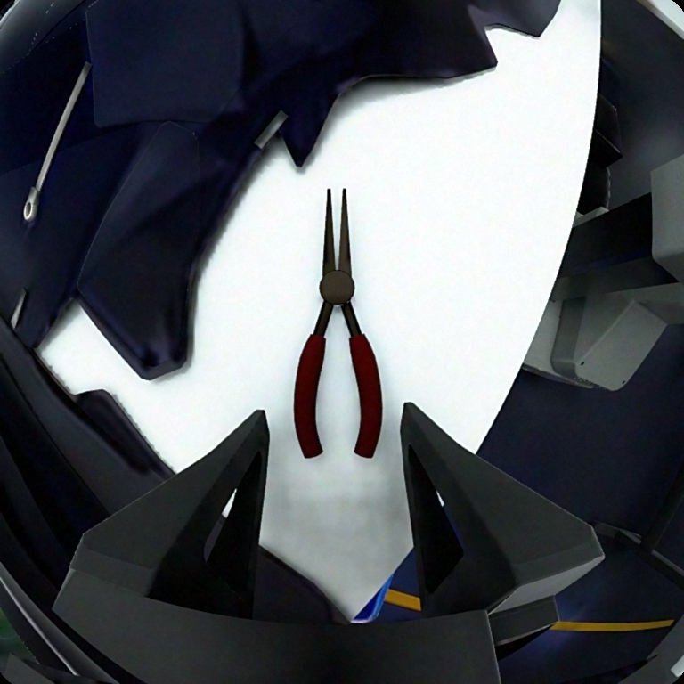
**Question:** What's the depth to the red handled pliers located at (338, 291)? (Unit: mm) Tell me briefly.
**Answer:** Looks like 134 mm.

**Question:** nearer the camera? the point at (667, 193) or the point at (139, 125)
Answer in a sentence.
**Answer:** The point at (139, 125) sits closer.

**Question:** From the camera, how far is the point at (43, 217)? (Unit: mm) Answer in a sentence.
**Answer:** I'd say 124 mm.

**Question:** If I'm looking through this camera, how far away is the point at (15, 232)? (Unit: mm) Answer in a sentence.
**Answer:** The camera is 128 mm from the point at (15, 232).

